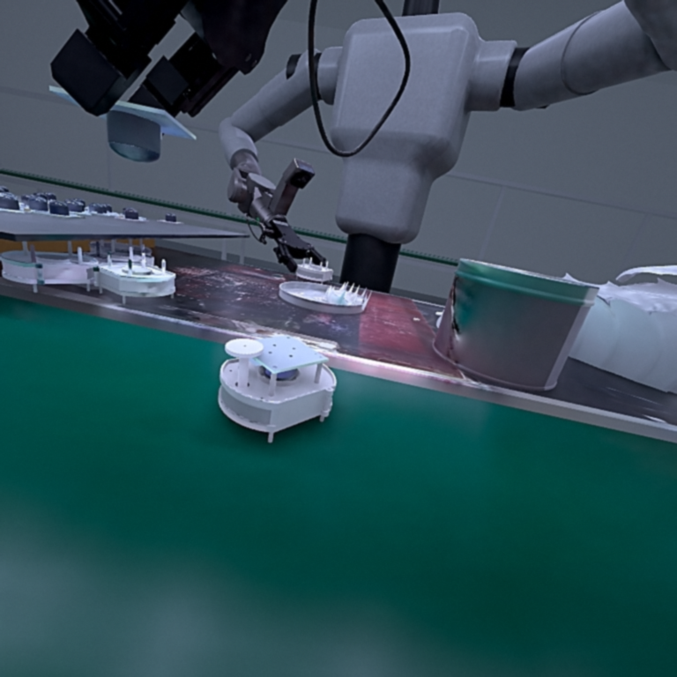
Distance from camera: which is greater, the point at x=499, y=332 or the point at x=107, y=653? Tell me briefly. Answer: It's the point at x=499, y=332.
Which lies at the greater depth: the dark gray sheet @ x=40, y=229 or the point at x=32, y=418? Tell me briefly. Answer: the dark gray sheet @ x=40, y=229
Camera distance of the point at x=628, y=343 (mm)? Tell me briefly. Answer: Depth: 385 mm.
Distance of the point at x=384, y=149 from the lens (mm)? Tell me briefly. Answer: That's 618 mm.
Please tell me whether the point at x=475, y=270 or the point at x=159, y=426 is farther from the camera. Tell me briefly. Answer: The point at x=475, y=270 is deeper.
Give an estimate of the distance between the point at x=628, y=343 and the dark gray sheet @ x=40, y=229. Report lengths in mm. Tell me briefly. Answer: Somewhere around 650 mm.
